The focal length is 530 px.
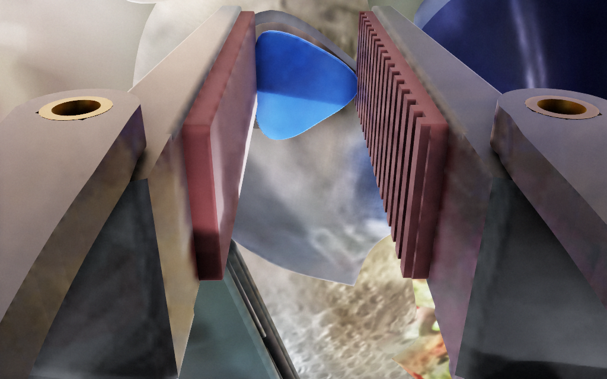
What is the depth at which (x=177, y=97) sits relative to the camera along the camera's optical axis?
0.207ft

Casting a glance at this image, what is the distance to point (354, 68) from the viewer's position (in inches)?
5.03

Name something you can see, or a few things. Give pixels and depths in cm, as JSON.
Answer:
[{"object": "phone", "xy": [234, 248], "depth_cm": 15.9}, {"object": "blue plastic pick", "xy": [283, 74], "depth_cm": 12.1}]

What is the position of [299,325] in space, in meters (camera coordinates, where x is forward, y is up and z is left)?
(0.191, -0.049, 0.001)

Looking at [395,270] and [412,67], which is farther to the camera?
[395,270]

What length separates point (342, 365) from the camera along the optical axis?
213 mm

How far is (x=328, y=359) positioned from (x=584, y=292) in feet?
0.552

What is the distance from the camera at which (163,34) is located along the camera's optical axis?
125 millimetres

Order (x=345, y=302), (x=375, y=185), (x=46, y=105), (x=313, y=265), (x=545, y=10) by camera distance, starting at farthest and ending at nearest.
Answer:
(x=345, y=302) → (x=313, y=265) → (x=375, y=185) → (x=545, y=10) → (x=46, y=105)

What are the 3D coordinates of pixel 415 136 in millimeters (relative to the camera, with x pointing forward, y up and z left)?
(61, 6, -13)

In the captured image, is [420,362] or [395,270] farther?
[420,362]

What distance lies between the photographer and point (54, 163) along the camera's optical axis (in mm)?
36

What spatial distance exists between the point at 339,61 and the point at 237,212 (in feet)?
0.176

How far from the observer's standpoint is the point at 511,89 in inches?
5.04

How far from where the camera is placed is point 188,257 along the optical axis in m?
0.061

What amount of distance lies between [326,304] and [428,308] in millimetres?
41

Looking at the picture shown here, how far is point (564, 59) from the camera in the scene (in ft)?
0.408

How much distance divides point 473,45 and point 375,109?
4.7cm
